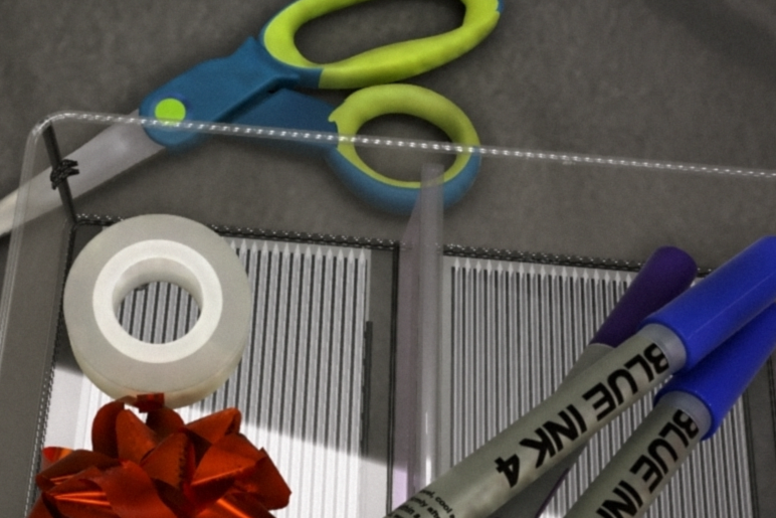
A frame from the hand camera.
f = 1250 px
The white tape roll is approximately 0.053m in width.
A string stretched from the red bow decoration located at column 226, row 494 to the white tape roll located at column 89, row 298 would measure 0.073m.
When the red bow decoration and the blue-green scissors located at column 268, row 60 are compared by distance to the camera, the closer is the red bow decoration.
